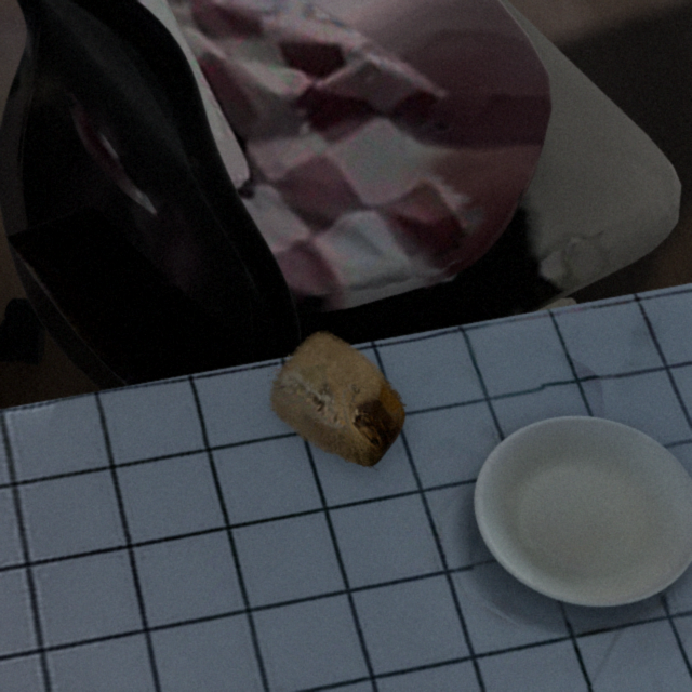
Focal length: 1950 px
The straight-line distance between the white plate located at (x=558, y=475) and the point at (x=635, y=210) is 2.2 feet.
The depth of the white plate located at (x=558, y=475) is 4.5 feet.
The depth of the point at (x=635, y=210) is 6.5 feet.
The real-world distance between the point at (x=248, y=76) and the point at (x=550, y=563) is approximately 2.6 feet.
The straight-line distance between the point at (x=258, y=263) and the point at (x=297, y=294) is 0.4 feet.
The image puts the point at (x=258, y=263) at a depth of 5.7 feet.
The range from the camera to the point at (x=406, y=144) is 6.4 feet.
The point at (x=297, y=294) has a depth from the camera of 6.1 feet.
